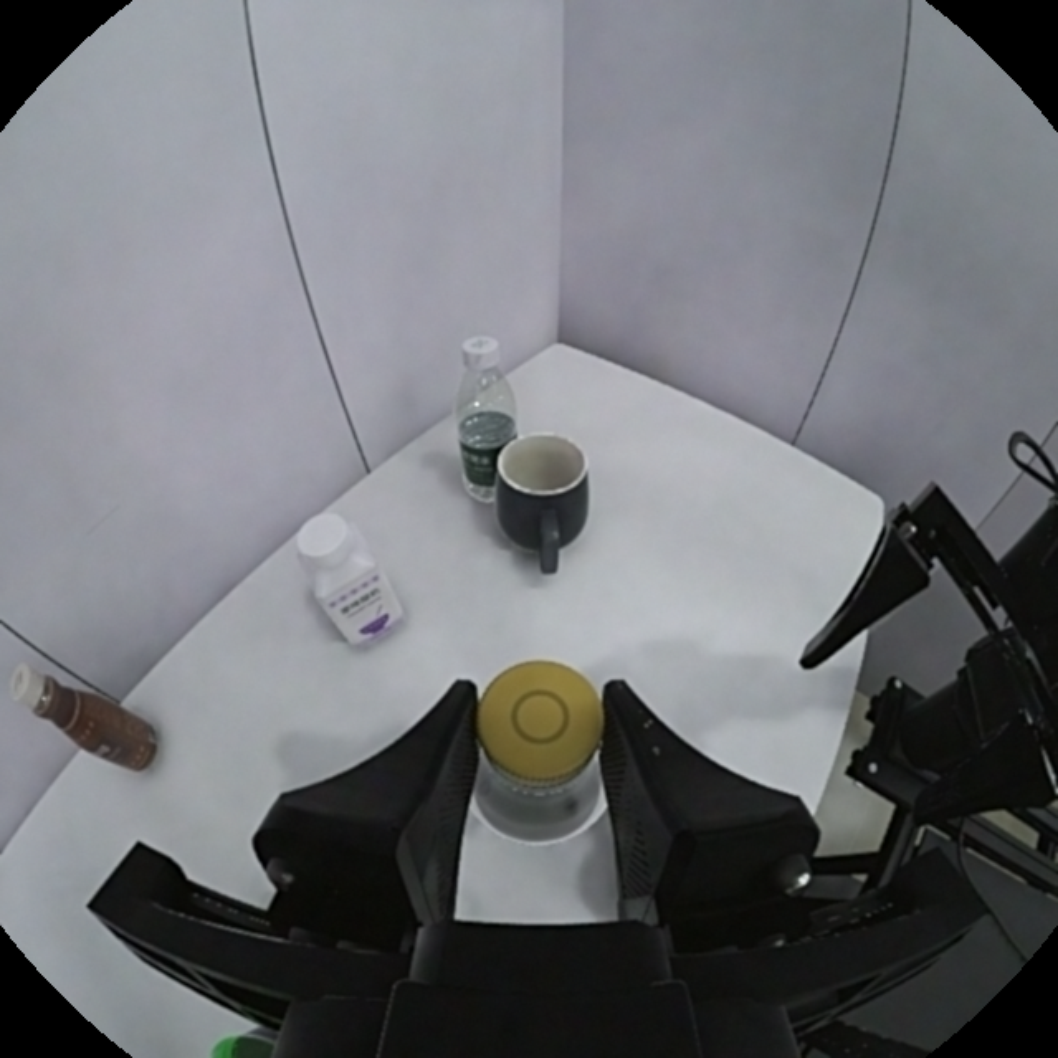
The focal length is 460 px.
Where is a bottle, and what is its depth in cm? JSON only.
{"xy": [526, 743], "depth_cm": 9.4}
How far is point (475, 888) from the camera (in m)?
0.257
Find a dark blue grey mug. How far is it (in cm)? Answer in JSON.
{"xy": [538, 501], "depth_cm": 38.1}
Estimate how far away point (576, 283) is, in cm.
62.2
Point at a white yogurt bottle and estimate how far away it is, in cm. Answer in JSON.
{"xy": [356, 581], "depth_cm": 31.9}
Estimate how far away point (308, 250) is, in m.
0.314
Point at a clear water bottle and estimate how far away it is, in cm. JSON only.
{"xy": [488, 392], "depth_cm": 38.2}
